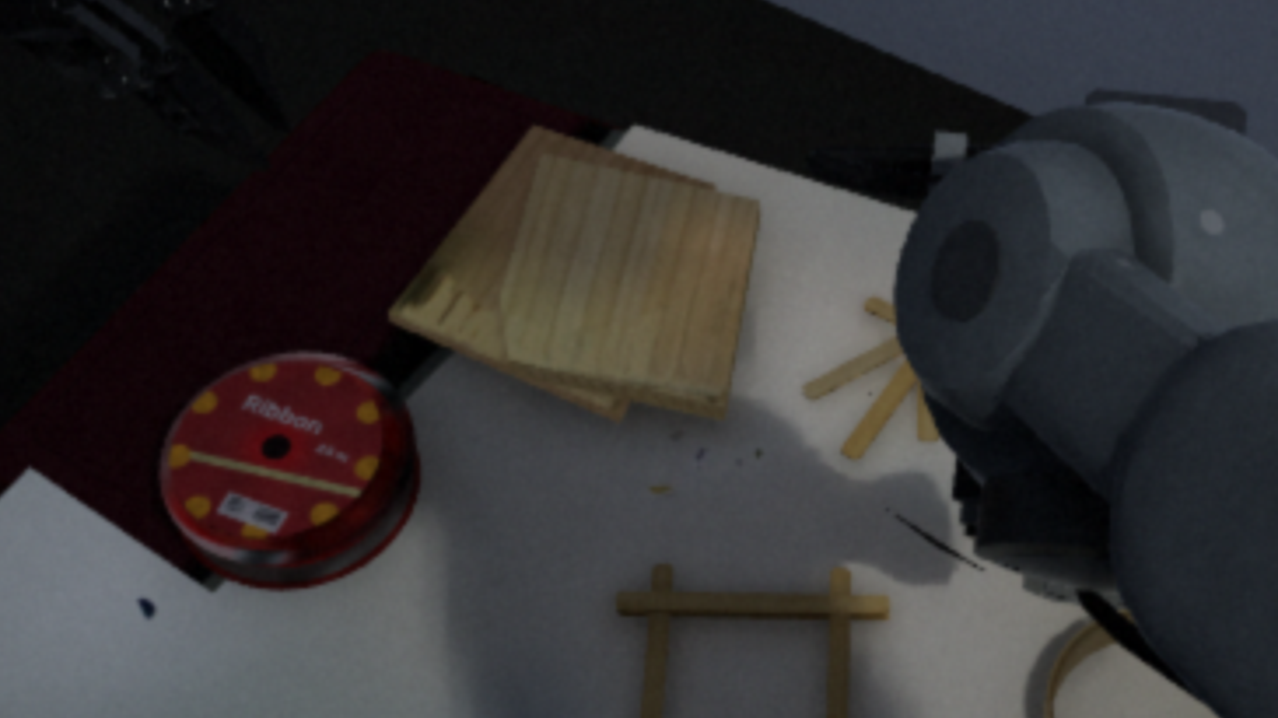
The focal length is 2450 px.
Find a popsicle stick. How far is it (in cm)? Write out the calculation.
Position in the image: (681, 607)
Opposite edges: (617, 600), (889, 605)
Size in the image = sqrt((889 - 617)**2 + (605 - 600)**2) = 272 px
True size ~ 11.2 cm
Distance = focal length * true size / size in the image = 2450 * 11.2 / 272 = 100.9 cm
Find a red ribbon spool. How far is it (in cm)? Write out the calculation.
Position in the image: (267, 464)
Opposite edges: (161, 472), (420, 472)
Size in the image = 420 - 161 = 259 px
True size ~ 10.9 cm
Distance = focal length * true size / size in the image = 2450 * 10.9 / 259 = 103.1 cm
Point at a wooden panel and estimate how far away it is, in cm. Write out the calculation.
Position in the image: (674, 295)
Opposite edges: (511, 261), (745, 311)
Size in the image = sqrt((745 - 511)**2 + (311 - 261)**2) = 239 px
True size ~ 11.0 cm
Distance = focal length * true size / size in the image = 2450 * 11.0 / 239 = 112.8 cm
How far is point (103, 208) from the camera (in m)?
2.075
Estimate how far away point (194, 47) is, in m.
0.935
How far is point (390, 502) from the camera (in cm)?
102.3
